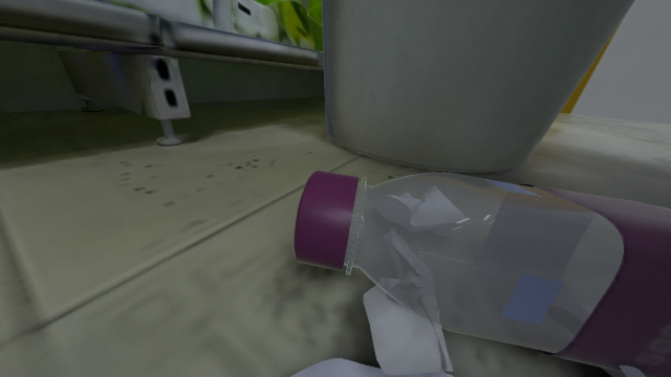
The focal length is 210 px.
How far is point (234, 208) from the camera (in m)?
0.143
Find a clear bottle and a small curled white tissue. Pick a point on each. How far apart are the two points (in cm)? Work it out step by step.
Clear bottle: at (440, 234), depth ≈ 5.8 cm
Small curled white tissue: at (416, 344), depth ≈ 5.9 cm
Difference across the image ≈ 3.1 cm
Depth difference = 5.9 - 5.8 = 0.1 cm
Straight-line distance = √(difference across the image² + depth difference²) = √(3.1² + 0.1²) = 3.1 cm
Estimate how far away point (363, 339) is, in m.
0.077
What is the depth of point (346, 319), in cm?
8.3
